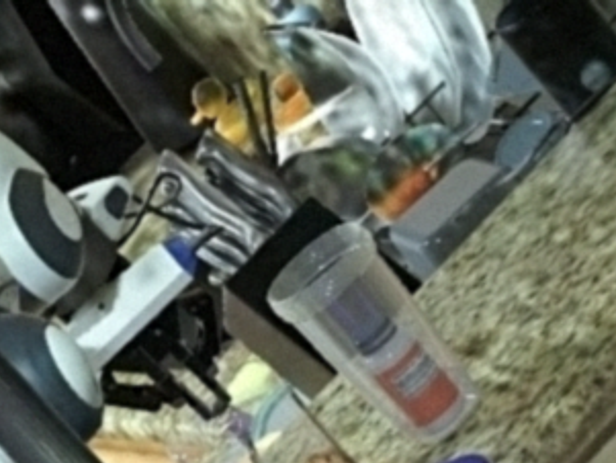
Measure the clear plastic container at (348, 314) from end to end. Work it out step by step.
Real size ~ 19.9 cm
Edges: (302, 252), (467, 417)
Size in the image = sqrt((467 - 302)**2 + (417 - 252)**2) = 233 px
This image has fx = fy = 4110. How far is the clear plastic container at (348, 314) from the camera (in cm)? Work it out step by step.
Distance = focal length * real size / size in the image = 4110 * 19.9 / 233 = 351.0 cm
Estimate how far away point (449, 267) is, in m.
3.822
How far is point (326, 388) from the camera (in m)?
3.795
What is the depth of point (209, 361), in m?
3.449
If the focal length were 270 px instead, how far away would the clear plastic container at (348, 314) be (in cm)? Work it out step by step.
Distance = focal length * real size / size in the image = 270 * 19.9 / 233 = 23.1 cm
